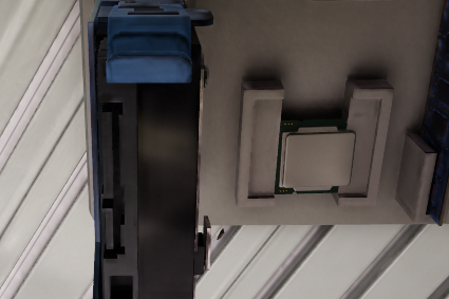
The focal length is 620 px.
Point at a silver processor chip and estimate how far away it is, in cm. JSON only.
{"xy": [311, 162], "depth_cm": 28.4}
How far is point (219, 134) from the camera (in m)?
0.293
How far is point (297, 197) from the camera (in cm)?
30.5
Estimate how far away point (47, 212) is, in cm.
31.7
